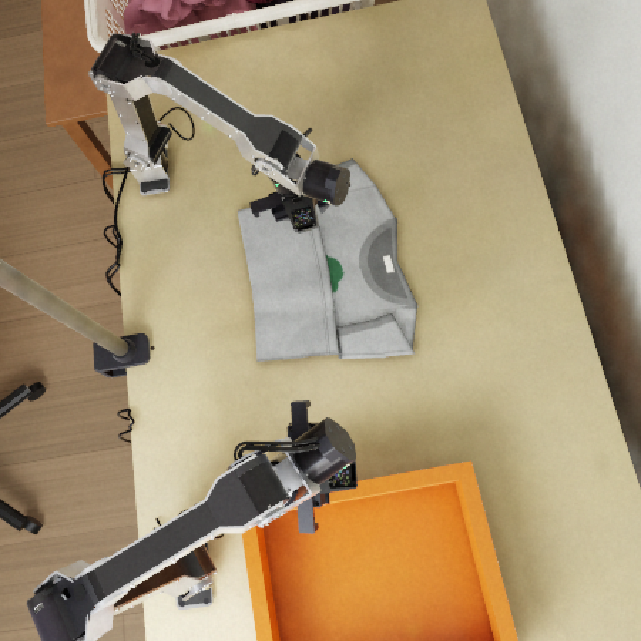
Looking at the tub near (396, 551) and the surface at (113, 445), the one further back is the surface at (113, 445).
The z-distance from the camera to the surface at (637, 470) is 5.0 ft.
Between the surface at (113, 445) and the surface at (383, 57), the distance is 4.3 ft.
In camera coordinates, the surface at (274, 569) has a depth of 3.7 ft.
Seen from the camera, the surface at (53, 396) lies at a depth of 6.9 ft.
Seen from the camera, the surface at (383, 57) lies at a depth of 4.5 ft.
